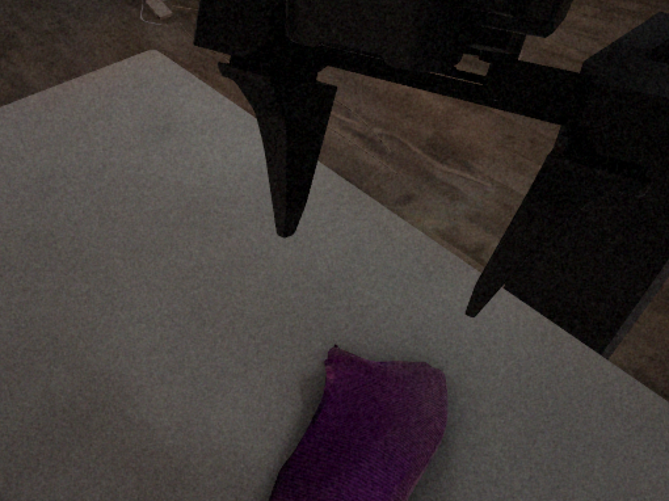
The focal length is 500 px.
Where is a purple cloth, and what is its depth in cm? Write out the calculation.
Position in the image: (405, 411)
Endpoints: (312, 417), (428, 465)
Size in the image = √((428 - 312)² + (465 - 417)²) = 126 px
Real size ≈ 7.4 cm
Distance = focal length · real size / size in the image = 500 · 7.4 / 126 = 29.4 cm
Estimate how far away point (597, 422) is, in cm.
32.1
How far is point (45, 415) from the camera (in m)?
0.350
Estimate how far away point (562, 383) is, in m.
0.341
